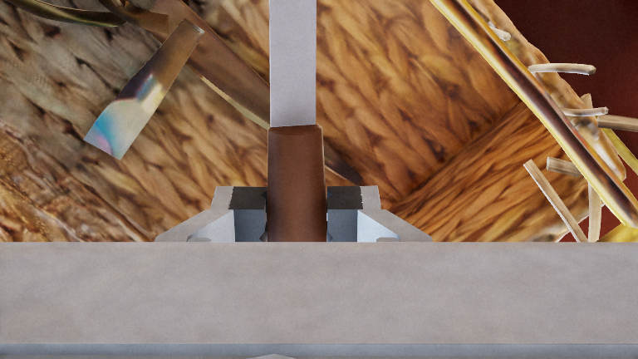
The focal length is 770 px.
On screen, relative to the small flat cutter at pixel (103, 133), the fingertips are lower.
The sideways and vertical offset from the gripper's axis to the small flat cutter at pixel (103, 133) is 120mm to the left and 65mm down.
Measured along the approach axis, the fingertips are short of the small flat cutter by 216mm.
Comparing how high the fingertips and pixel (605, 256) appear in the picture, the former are higher.
